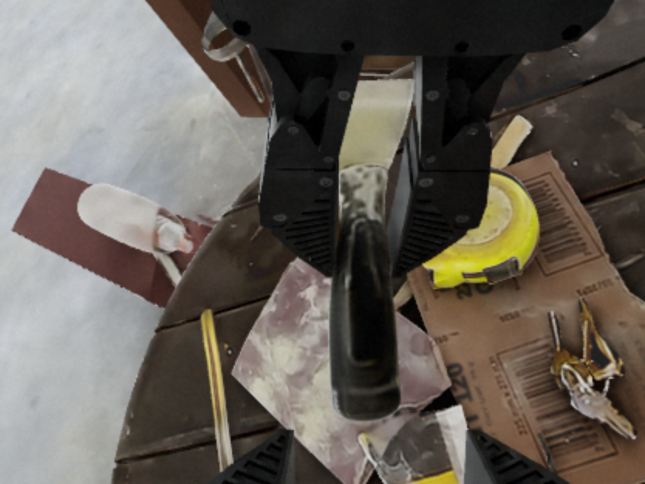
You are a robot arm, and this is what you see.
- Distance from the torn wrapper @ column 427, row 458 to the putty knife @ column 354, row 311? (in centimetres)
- Close to 16.8 centimetres.
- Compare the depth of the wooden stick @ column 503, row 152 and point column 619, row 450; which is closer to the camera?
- Point column 619, row 450, by the look of it.
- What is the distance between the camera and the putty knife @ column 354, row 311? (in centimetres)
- I'd say 20.3 centimetres.
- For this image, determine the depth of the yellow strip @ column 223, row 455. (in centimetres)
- Maybe 38.0 centimetres.
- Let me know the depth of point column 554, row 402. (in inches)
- 12.0 inches, roughly.
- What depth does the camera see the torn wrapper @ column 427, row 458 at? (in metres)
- Around 0.318 metres.
